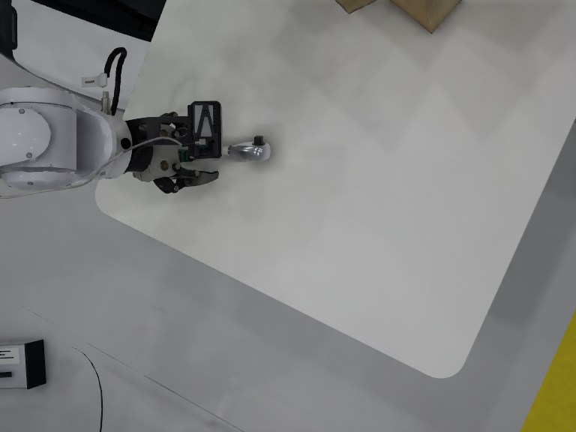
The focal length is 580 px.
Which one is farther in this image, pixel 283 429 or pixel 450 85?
pixel 283 429

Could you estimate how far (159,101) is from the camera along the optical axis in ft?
2.873

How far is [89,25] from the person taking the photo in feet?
4.064

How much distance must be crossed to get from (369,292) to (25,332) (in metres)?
1.305

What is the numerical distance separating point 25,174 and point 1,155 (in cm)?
3.1

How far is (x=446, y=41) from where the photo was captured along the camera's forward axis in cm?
74.6

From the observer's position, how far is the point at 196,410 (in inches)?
60.14

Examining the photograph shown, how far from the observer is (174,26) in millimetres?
872

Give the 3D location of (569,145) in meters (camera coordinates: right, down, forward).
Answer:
(0.612, -0.154, 1.270)

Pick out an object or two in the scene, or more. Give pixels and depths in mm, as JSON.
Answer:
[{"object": "ratchet wrench", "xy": [244, 151], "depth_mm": 795}]

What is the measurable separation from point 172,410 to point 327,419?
424mm

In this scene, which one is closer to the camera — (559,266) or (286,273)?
(286,273)

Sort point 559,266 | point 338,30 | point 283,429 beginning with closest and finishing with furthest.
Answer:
point 338,30 < point 559,266 < point 283,429

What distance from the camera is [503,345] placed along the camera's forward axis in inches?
51.14

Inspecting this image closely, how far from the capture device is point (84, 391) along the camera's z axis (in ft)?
5.371

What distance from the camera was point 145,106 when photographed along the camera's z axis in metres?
0.883

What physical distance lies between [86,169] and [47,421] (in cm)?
127.7

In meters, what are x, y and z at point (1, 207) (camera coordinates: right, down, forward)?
(-0.858, -0.026, 1.749)
